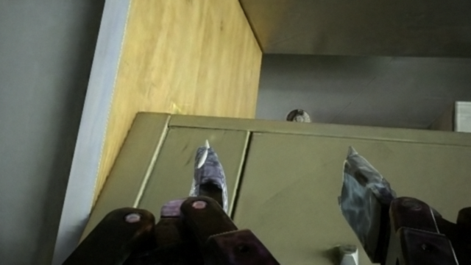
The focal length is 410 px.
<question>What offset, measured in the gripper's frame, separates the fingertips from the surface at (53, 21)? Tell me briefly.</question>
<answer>Go 19.4cm left, 4.2cm up and 32.3cm forward.</answer>
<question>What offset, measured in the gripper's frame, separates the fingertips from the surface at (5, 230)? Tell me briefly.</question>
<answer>Go 22.8cm left, 14.7cm down and 21.2cm forward.</answer>
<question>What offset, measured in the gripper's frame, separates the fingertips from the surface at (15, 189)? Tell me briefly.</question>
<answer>Go 22.2cm left, 11.4cm down and 23.2cm forward.</answer>
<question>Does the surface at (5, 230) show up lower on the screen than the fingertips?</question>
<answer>Yes.</answer>
